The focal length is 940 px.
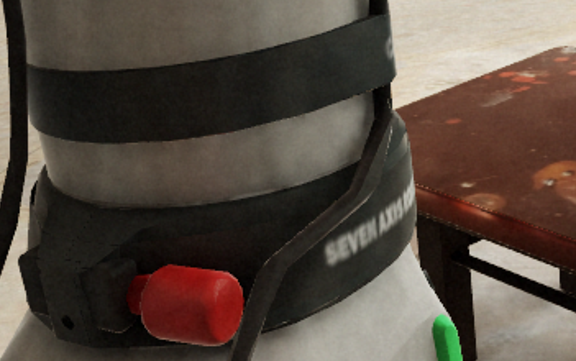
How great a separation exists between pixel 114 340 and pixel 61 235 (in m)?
0.032

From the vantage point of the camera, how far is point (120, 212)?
0.852 ft

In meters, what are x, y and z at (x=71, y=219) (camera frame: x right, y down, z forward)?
(-0.060, 0.011, 0.266)

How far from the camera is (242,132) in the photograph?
0.249 metres

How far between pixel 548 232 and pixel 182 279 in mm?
333

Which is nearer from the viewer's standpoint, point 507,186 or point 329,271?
point 329,271

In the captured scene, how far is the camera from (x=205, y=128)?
0.247 metres

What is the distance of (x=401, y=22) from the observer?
1.962 metres

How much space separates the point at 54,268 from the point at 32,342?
0.038 metres

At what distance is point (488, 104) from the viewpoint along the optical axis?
73.1cm

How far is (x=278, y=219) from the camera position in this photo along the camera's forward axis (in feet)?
0.835

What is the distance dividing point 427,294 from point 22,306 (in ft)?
2.433

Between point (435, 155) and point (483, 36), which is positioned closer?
point (435, 155)

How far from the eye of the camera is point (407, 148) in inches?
11.50

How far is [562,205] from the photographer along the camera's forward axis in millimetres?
548

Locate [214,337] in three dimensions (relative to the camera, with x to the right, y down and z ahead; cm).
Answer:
(-1.8, 3.9, 23.6)

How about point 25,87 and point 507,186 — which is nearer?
point 25,87
